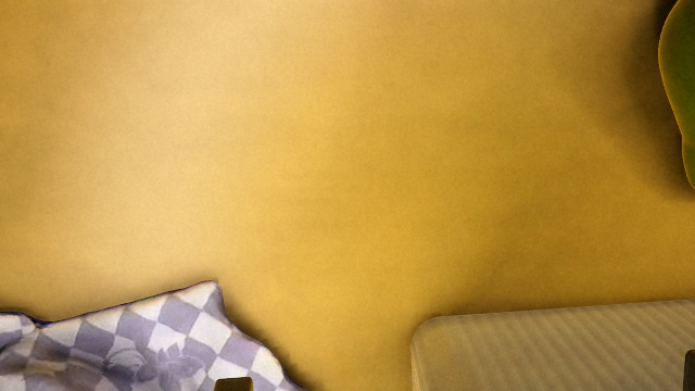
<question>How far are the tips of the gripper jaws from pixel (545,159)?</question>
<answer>195 millimetres.</answer>
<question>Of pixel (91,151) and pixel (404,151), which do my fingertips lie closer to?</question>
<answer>Pixel (404,151).</answer>
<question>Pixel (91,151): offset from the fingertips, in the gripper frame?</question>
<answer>Left: 124 millimetres, up: 25 millimetres, forward: 180 millimetres.</answer>
